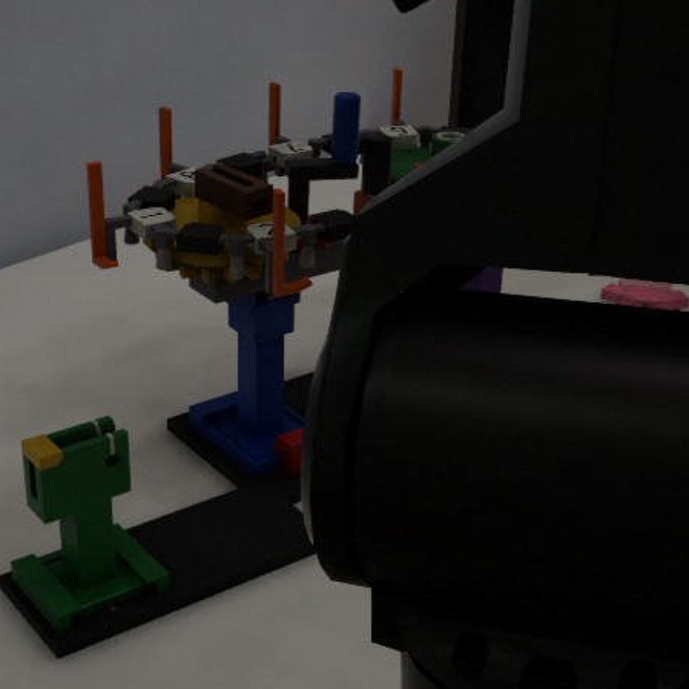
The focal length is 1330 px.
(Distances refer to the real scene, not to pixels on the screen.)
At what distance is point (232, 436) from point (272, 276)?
0.154 meters

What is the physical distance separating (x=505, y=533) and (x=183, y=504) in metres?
0.544

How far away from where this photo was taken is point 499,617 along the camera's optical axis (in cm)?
24.7

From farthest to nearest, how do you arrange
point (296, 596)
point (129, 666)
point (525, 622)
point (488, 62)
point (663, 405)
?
point (488, 62)
point (296, 596)
point (129, 666)
point (525, 622)
point (663, 405)

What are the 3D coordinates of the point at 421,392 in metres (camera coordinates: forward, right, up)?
(0.234, 0.013, -0.008)

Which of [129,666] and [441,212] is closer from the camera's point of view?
[441,212]

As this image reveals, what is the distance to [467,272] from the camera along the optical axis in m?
0.280

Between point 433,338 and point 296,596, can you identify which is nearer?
point 433,338

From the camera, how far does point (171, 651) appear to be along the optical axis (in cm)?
64.2

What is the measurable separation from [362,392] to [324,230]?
461 mm

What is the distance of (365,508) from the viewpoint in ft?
0.779

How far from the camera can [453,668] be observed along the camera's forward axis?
244 mm

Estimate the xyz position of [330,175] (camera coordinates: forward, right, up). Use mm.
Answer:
(747, -8, 95)

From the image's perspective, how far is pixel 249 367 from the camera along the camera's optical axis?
778 millimetres

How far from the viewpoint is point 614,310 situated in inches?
9.57

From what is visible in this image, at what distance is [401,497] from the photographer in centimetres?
23.4

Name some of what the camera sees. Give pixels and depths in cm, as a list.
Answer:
- chain (155,203): 72.3 cm
- black peg (378,178): 77.8 cm
- green post (89,571): 65.6 cm
- blue post (260,359): 77.1 cm
- crank (346,134): 73.8 cm

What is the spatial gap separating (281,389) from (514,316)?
554 millimetres
